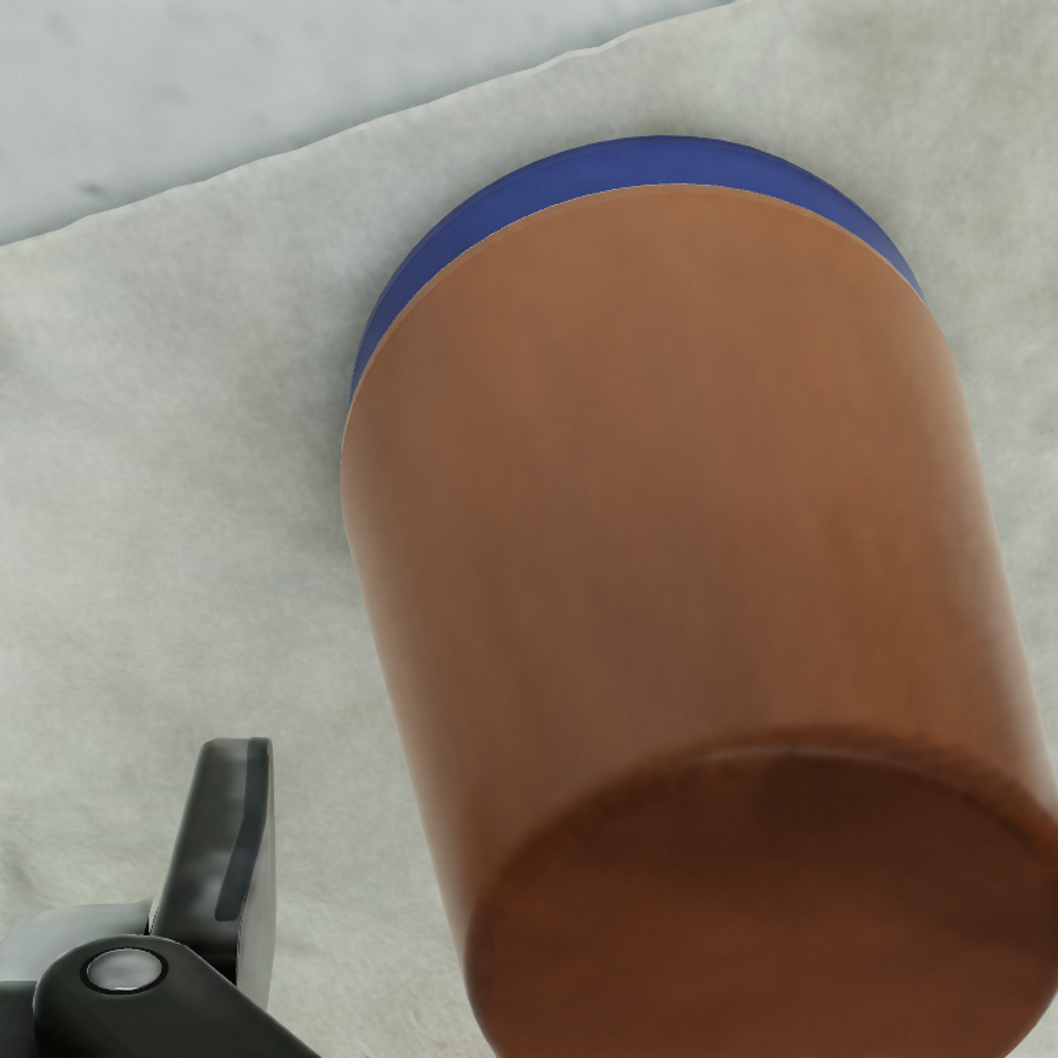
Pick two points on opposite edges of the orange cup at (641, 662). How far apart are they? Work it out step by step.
Physical size ≈ 6.0 cm
Edge pixels: (394, 721), (1006, 576)
Size in the image = √((1006 − 394)² + (721 − 576)²) = 629 px
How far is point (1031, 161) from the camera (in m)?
0.210
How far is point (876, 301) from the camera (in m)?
0.186
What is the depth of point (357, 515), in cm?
19.8
